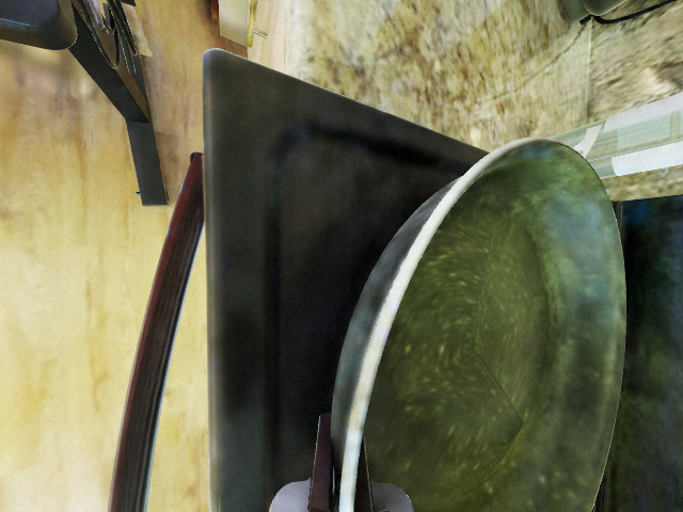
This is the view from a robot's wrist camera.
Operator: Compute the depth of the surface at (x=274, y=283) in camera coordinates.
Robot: 0.096 meters.
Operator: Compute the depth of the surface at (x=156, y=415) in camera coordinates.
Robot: 0.129 meters.
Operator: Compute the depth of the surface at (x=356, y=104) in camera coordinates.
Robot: 0.107 meters.
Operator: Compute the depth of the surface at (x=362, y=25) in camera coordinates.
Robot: 0.171 meters.
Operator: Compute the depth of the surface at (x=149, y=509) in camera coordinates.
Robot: 0.849 meters.
